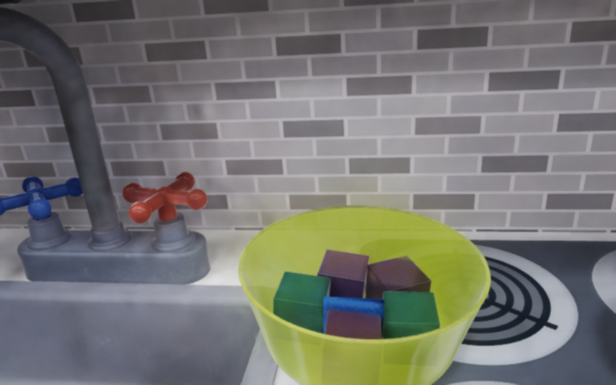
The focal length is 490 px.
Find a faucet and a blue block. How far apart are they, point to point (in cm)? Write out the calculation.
Faucet: pixel (88, 149), depth ≈ 29.8 cm
Blue block: pixel (346, 305), depth ≈ 23.4 cm
Offset in the image plane ≈ 17.1 cm
Depth offset = 29.8 - 23.4 = 6.4 cm
Distance = √(offset in the image plane² + depth offset²) = √(17.1² + 6.4²) = 18.3 cm
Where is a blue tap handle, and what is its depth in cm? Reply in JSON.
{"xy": [73, 188], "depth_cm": 33.0}
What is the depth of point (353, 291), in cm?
26.4
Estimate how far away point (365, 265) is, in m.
0.273
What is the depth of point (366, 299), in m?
0.232
